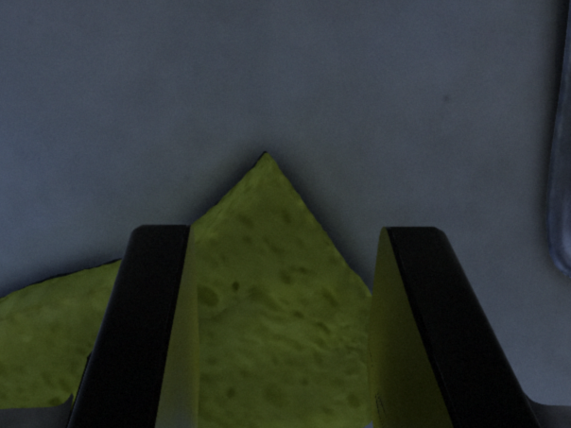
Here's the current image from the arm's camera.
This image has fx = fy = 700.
camera-to-surface at column 338, row 50 distance (centimeters): 17.8
the surface at column 143, row 88 depth (centimeters): 17.5
dist the surface at column 22, row 224 to the surface at column 143, row 88 (centimeters): 4.8
sensor-to-surface at column 27, row 116 distance (centimeters): 17.5
